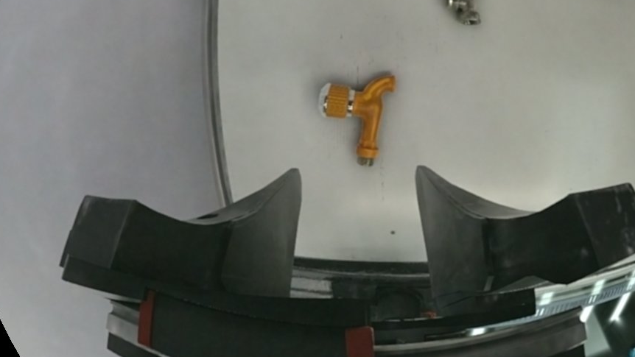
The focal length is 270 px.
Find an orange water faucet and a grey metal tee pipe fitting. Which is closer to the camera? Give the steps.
Orange water faucet: at (333, 96), depth: about 28.6 cm
Grey metal tee pipe fitting: at (456, 1), depth: about 25.5 cm
Depths: 25.5 < 28.6
Answer: grey metal tee pipe fitting
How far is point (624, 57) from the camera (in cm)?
24.2
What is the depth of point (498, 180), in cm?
31.4
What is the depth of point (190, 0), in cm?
32.6
